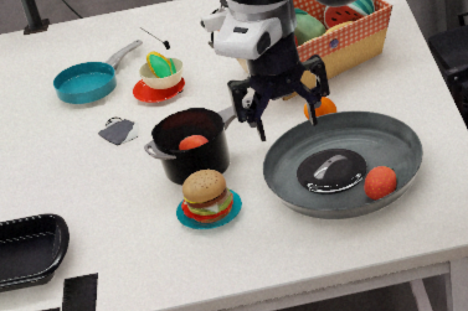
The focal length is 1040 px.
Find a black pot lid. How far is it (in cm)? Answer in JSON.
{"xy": [317, 177], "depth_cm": 160.2}
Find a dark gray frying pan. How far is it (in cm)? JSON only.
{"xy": [391, 135], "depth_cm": 167.7}
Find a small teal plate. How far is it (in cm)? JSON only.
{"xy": [179, 210], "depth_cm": 159.7}
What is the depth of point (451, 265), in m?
1.508
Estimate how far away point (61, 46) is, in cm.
206.1
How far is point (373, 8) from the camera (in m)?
1.847
